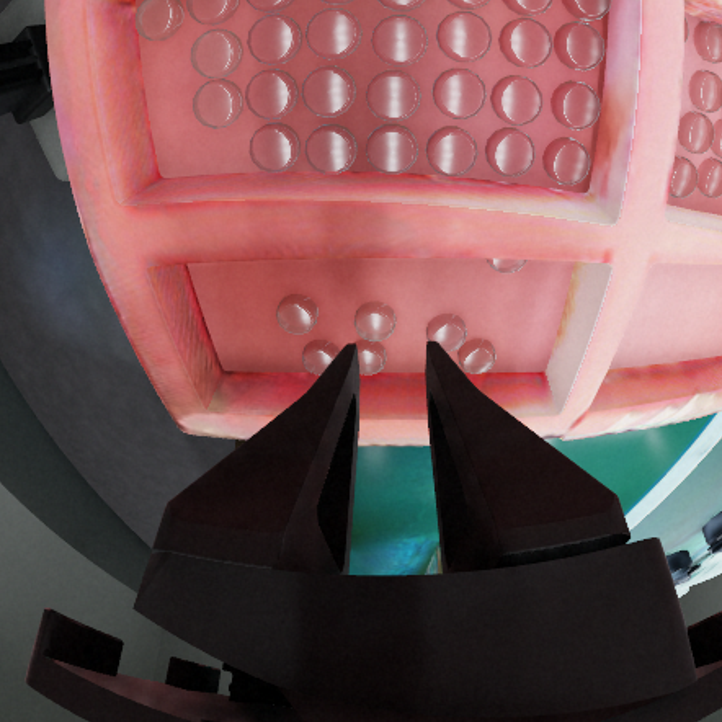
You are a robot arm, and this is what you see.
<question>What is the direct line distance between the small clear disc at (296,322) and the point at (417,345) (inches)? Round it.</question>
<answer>2 in</answer>
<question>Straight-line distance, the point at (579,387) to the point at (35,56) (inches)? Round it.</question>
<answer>34 in</answer>
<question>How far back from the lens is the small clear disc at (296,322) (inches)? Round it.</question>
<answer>5 in</answer>
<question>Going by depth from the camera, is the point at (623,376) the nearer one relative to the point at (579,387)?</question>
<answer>No</answer>
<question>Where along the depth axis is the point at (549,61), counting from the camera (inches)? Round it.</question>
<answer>3 in</answer>
